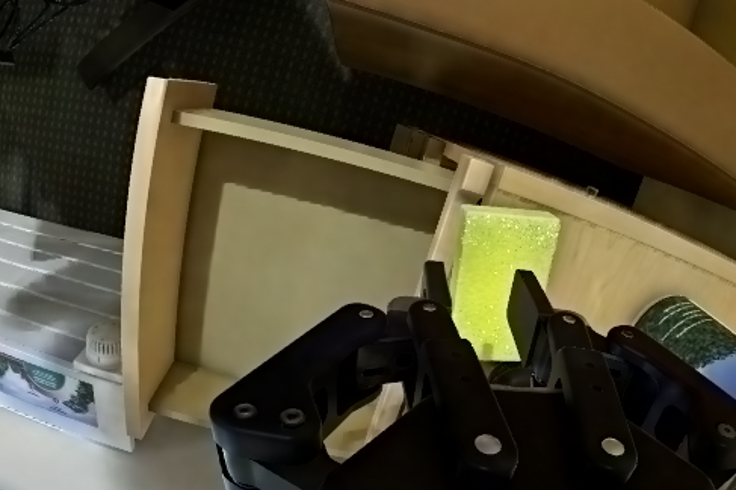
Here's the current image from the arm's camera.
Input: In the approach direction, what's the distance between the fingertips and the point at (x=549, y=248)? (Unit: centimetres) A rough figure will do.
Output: 12
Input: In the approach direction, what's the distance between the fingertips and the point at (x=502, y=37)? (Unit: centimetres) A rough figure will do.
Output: 19
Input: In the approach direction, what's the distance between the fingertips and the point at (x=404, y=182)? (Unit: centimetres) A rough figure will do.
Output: 32
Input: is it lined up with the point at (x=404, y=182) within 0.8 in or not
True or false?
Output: False
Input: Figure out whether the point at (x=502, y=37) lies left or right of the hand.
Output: right
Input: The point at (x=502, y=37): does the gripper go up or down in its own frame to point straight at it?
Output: up
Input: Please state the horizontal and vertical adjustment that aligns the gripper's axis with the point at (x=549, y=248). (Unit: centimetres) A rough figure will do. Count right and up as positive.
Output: (7, -3)
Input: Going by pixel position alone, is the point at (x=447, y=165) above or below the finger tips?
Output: Above
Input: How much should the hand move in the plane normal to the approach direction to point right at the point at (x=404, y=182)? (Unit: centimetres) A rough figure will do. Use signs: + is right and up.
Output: (-4, -3)
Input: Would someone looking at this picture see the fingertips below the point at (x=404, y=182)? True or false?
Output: True
